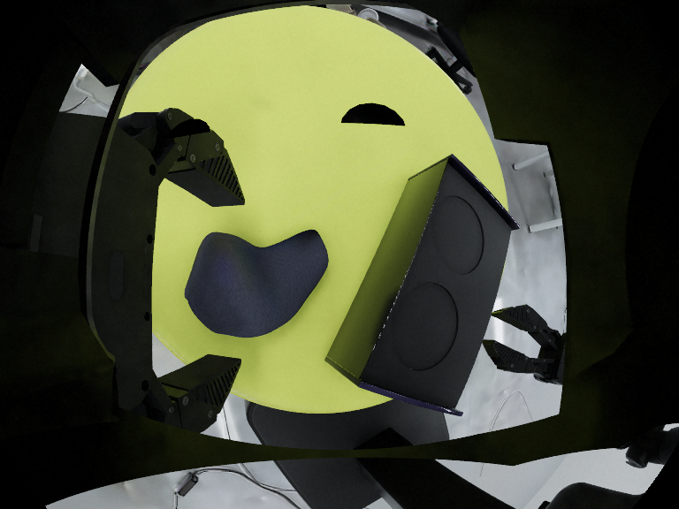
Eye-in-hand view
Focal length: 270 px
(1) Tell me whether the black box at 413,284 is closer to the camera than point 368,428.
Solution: Yes.
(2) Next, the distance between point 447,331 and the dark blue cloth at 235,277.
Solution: 202 millimetres.
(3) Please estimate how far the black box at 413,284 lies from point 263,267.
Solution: 132 millimetres.
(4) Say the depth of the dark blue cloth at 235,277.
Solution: 187 millimetres.
